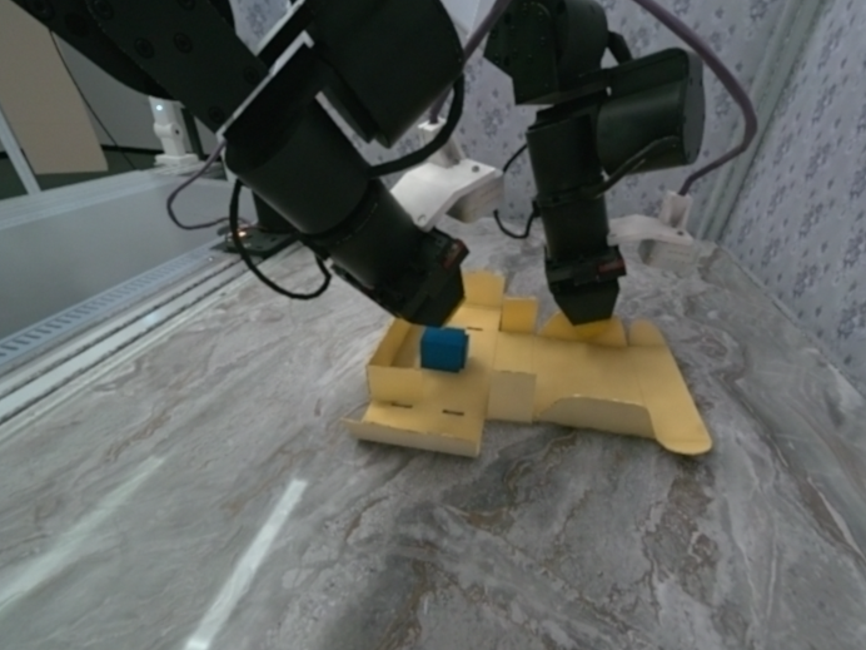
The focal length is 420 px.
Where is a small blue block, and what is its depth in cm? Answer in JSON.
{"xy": [444, 342], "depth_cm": 38.2}
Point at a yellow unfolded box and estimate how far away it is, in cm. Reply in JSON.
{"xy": [603, 396], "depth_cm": 38.0}
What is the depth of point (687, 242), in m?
0.348
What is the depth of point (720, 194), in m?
0.804
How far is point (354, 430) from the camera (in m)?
0.305
